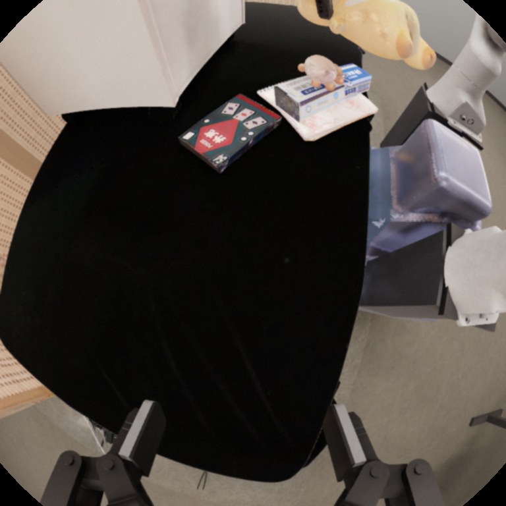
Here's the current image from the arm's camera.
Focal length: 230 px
The distance separating the plush keychain at pixel (322, 76) from the fingertips is 437 millimeters.
The gripper's remaining advance to be level with the point at (334, 16) is 157 millimeters.
With respect to the fingers, the white spiral sketchbook at pixel (337, 118) is located on the right.
Relative to where the gripper currently aims, the point at (283, 236) lies 47 millimeters to the right and 57 millimeters up.
Lining my fingers up with the point at (127, 210) takes a sideways move of 193 millimeters to the left.
